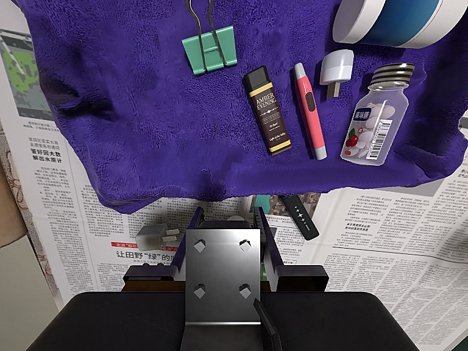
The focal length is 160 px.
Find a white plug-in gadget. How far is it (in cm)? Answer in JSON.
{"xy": [334, 72], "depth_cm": 13.3}
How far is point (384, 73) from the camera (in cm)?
13.6
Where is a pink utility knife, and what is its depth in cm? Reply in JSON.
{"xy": [304, 87], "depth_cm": 14.2}
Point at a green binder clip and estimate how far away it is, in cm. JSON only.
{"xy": [216, 50], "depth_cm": 13.2}
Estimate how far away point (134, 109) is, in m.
0.16
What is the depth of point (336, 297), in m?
0.07
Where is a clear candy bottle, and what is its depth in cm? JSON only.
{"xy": [380, 130], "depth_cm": 14.3}
